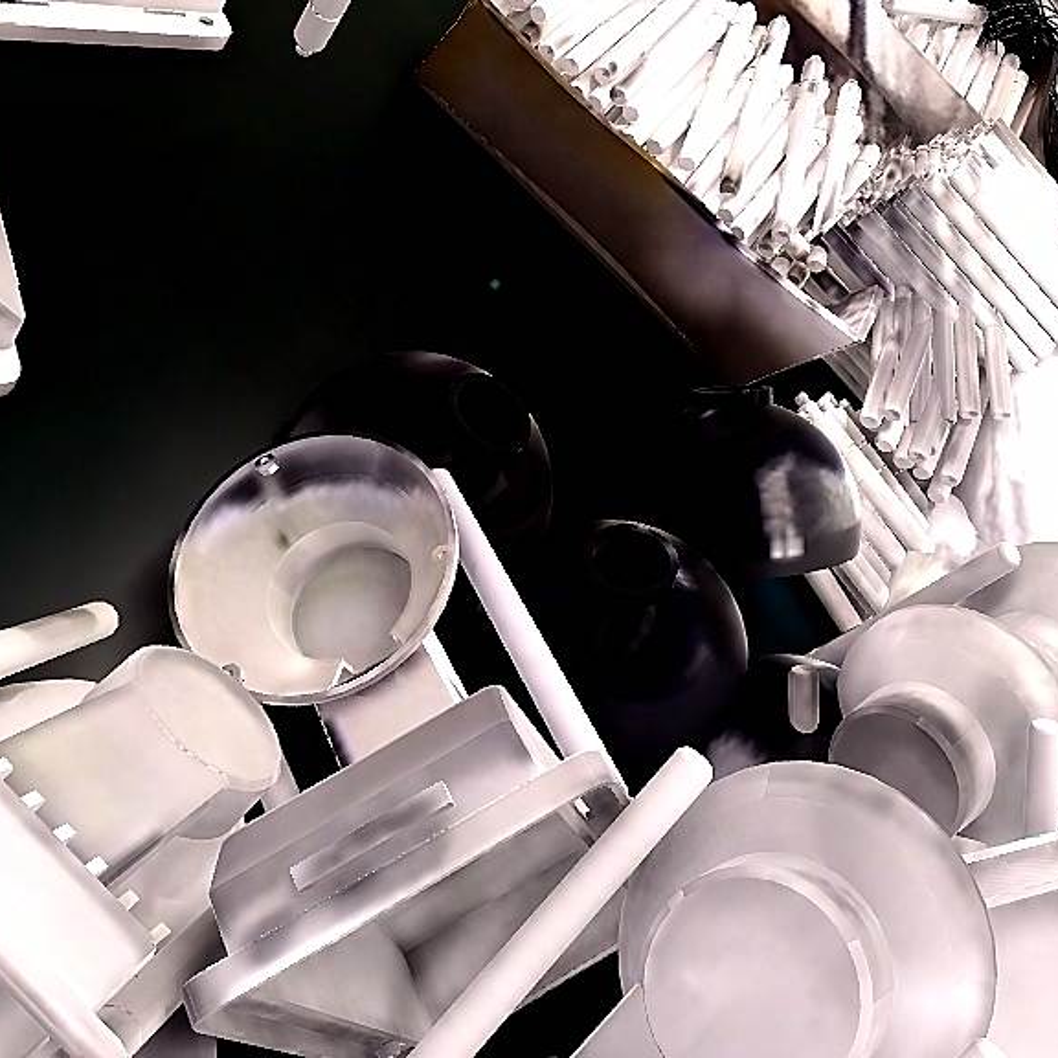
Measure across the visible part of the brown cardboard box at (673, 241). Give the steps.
Real size ≈ 23.0 cm
Edges: (421, 56), (826, 354)
Size in the image = sqrt((826 - 421)^2 + (354 - 56)^2) = 503 px
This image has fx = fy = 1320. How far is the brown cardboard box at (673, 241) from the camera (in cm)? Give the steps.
Distance from the camera = focal length * real size / size in the image = 1320 * 23.0 / 503 = 60.4 cm
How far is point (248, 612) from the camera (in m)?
0.400
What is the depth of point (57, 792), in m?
0.272
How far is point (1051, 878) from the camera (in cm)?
34.3
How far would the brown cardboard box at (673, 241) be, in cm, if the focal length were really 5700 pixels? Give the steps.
Distance from the camera = focal length * real size / size in the image = 5700 * 23.0 / 503 = 260.6 cm
